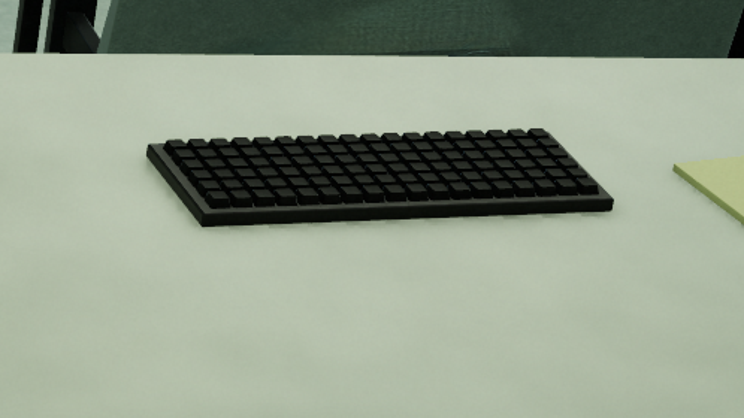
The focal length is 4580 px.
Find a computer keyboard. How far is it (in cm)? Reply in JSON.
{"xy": [332, 184], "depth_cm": 365.4}
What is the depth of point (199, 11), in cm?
409.7
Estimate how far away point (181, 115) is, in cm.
377.8
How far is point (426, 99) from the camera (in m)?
3.879
